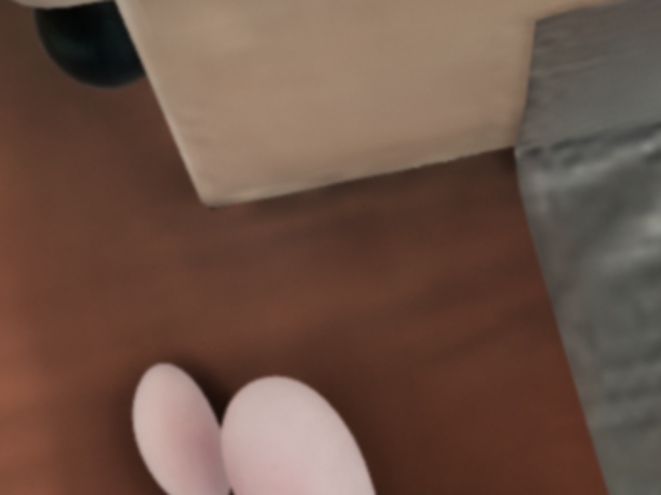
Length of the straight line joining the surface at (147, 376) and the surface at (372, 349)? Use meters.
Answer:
0.028
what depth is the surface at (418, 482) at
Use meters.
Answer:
0.203
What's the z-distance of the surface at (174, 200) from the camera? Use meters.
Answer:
0.210
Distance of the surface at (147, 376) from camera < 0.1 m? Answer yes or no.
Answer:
No.
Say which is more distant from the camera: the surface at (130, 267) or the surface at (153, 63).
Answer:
surface at (130, 267)
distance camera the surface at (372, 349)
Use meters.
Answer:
0.206
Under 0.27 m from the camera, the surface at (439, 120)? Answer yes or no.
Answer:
Yes.
